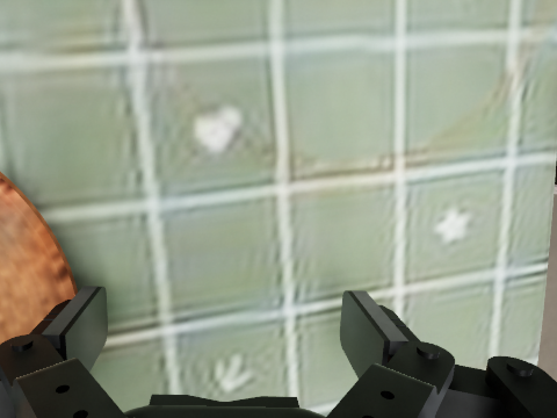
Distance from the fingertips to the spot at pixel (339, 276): 0.05 meters.
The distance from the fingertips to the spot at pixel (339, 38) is 0.11 meters.
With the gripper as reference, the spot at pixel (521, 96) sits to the right.
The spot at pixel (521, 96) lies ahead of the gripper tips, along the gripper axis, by 0.03 meters.
